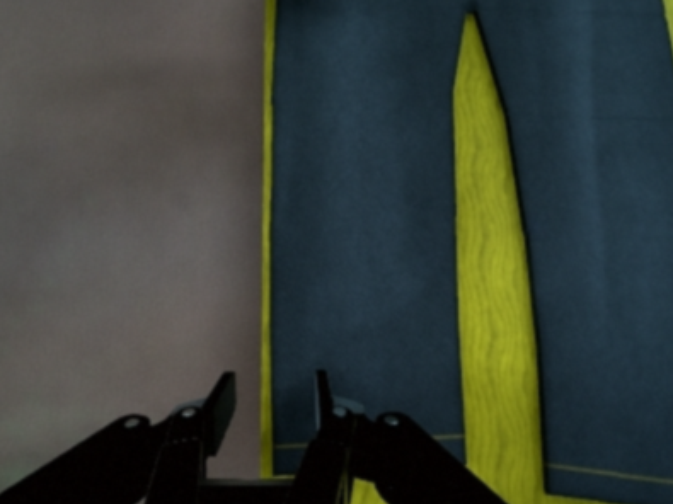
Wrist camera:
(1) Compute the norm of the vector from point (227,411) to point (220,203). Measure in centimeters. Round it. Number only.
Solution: 20
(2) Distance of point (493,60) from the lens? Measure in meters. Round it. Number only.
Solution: 0.23
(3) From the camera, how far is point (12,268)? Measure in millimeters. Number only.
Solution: 226
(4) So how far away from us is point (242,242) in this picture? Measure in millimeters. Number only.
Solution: 264
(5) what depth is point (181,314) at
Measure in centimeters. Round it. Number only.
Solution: 24
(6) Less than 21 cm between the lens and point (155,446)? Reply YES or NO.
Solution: YES
